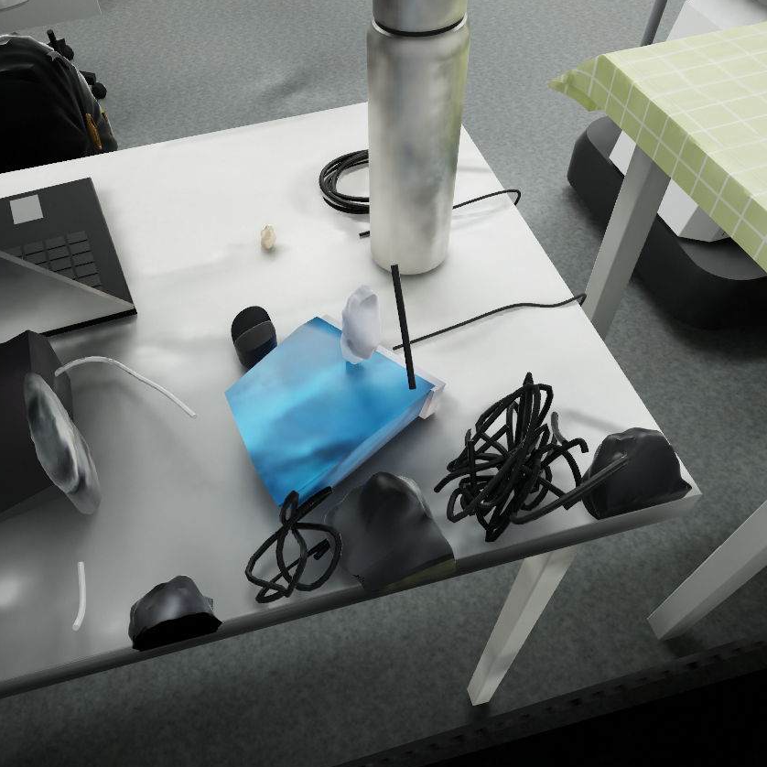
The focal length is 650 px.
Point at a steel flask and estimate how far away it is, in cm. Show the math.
Position in the image: (401, 177)
Endpoints: (367, 128), (461, 128)
Size in the image = 461 - 367 = 94 px
True size ≈ 7.6 cm
Distance from the camera = focal length * true size / size in the image = 650 * 7.6 / 94 = 52.6 cm
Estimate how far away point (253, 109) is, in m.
2.219
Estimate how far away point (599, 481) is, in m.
0.451
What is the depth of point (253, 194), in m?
0.729
